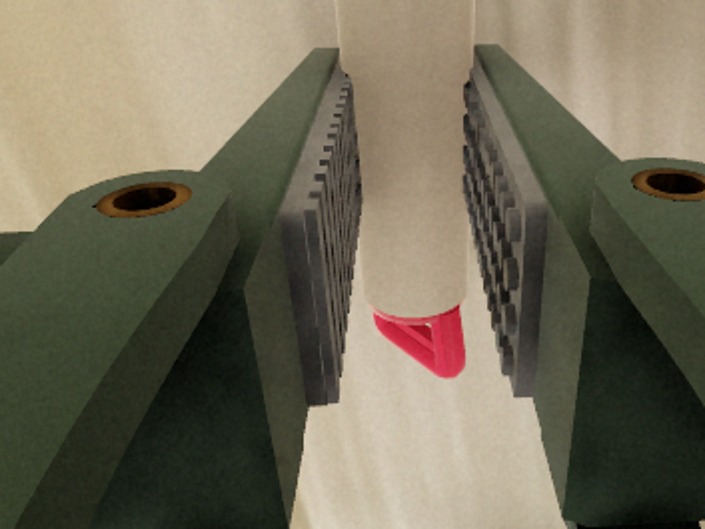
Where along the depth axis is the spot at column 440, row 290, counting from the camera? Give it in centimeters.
Depth: 11.8 centimeters.
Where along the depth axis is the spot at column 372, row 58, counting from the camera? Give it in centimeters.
Depth: 9.6 centimeters.
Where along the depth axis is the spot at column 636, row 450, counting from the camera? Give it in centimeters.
Depth: 4.8 centimeters.
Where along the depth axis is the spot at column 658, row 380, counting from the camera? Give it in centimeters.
Depth: 4.4 centimeters.
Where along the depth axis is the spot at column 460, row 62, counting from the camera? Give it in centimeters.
Depth: 9.7 centimeters.
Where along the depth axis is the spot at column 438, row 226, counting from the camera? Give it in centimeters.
Depth: 11.1 centimeters.
